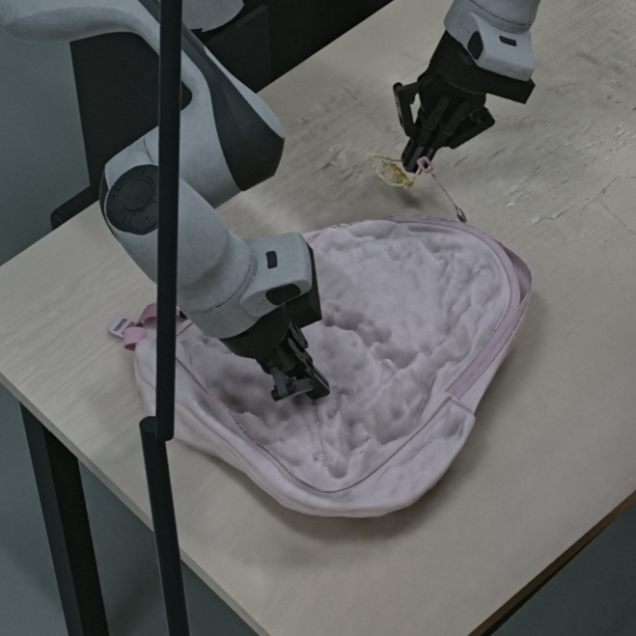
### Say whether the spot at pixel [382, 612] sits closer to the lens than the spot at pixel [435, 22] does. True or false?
True.

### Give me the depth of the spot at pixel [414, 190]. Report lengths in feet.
7.5

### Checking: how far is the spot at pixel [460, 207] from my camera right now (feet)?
7.4

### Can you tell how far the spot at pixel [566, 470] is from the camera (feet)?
6.6

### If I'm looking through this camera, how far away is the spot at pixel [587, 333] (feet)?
7.0

